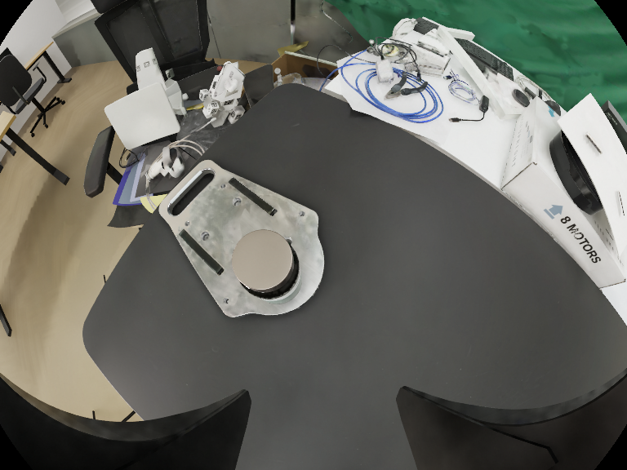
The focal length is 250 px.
[request] Find the distance between the surface at x=315, y=104 and the blue cable coil at x=407, y=118.
[reply] 0.196 m
[request] In this picture, how far from the camera is the white panel at x=136, y=128?
[reply] 0.603 m
[request] Say the depth of the surface at x=389, y=301.
[reply] 0.336 m
[request] Which has more distance from the camera: the blue cable coil at x=407, y=118 or the surface at x=279, y=283?
[reply] The blue cable coil at x=407, y=118
[request] Which is nearer to us in this shot, the surface at x=395, y=253 or the surface at x=264, y=6?
[reply] The surface at x=395, y=253
